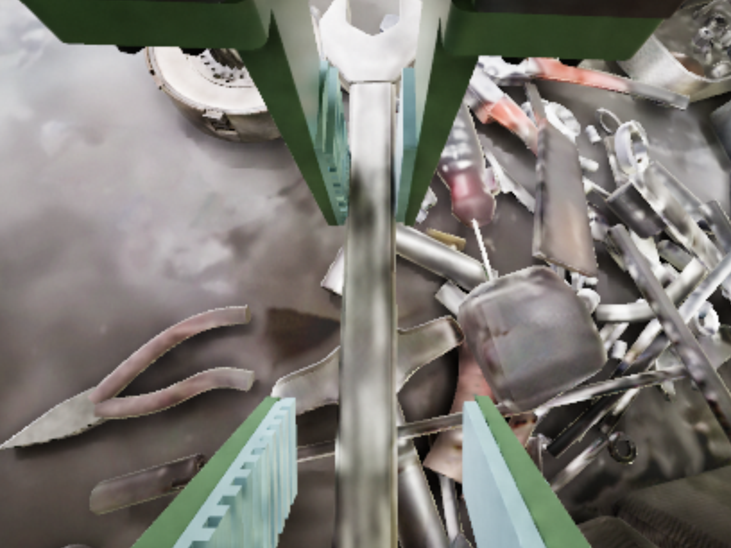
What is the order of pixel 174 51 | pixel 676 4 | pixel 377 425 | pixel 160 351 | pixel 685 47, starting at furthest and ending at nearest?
pixel 685 47, pixel 174 51, pixel 160 351, pixel 377 425, pixel 676 4

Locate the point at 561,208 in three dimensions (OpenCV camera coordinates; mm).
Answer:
(123, -41, 208)

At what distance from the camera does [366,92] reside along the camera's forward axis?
125 millimetres

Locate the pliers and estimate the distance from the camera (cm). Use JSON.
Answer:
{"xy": [99, 400], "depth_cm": 21.9}

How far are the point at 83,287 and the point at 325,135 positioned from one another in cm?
24.1

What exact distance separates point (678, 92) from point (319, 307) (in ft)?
1.041

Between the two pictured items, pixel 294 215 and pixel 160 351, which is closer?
pixel 160 351

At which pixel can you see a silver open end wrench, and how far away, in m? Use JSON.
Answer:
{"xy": [373, 457], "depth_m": 0.096}

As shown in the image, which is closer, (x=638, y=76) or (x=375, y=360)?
(x=375, y=360)

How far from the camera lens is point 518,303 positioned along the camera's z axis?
0.609ft

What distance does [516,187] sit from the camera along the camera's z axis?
9.98 inches

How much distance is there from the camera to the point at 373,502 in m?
0.094

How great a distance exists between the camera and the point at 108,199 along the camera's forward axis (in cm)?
25.9

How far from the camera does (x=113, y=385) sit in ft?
0.722

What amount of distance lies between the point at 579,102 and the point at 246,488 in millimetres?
349

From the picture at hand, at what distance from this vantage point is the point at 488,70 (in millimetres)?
265

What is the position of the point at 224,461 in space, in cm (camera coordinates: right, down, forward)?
(-2.4, 3.2, 6.7)

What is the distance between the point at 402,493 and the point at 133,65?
13.96 inches

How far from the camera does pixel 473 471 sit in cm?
7.5
